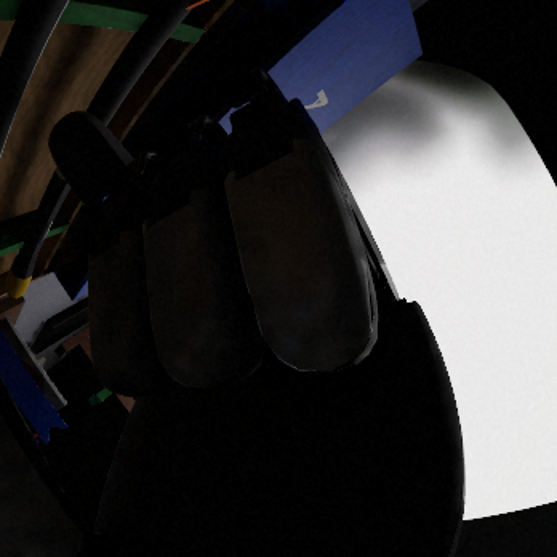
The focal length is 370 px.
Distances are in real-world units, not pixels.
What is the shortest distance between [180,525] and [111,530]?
0.022 meters

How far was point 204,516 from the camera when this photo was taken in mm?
62

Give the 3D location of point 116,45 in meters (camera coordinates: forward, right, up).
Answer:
(0.123, -0.064, 0.097)

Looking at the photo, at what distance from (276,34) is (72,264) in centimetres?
23.5

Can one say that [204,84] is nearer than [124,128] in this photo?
No

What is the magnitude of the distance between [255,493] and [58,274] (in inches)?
10.61

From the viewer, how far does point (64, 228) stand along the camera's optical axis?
0.205 metres

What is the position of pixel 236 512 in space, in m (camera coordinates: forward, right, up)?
(0.060, -0.007, -0.043)

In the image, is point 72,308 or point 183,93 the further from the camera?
point 72,308

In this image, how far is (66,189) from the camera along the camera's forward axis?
15.5 cm

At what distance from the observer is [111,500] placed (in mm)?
75

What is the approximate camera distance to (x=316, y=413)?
0.069 m

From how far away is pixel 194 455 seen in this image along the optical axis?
2.97 inches

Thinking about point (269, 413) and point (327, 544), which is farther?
point (269, 413)

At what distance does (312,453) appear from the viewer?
0.204ft

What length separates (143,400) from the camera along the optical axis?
0.102 metres

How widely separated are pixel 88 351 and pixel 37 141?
47.3 centimetres
